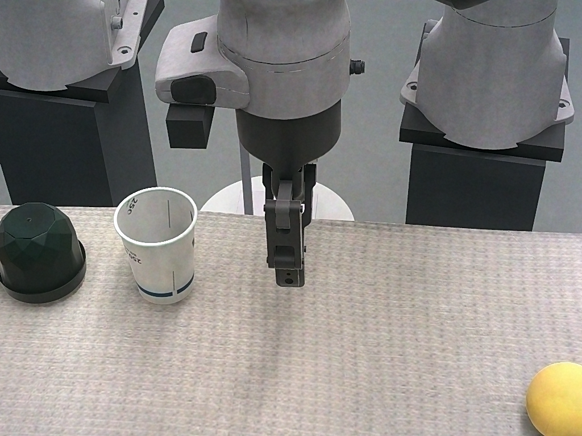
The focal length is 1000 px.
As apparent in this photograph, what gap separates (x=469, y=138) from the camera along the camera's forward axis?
103.9 centimetres

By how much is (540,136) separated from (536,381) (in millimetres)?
344

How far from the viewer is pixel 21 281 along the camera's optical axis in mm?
892

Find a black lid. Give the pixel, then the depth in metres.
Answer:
[68,288], 0.911 metres

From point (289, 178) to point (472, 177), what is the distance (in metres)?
0.415

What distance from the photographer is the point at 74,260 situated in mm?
909

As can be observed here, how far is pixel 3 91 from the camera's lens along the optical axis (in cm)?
114.9

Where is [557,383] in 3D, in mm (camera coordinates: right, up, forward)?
(205, -127, 767)

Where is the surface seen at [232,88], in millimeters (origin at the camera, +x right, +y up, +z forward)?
(-38, 85, 653)

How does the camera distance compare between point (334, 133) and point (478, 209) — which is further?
point (478, 209)

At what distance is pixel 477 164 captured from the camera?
105.8 cm

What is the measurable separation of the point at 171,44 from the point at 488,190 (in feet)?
1.640

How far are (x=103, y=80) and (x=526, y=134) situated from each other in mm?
471

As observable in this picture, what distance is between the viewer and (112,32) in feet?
3.801

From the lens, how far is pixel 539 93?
1021 millimetres

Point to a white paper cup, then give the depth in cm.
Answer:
[158, 275], 87.8 cm

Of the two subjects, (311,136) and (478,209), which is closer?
(311,136)

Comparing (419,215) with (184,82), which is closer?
(184,82)

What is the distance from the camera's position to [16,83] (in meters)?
1.132
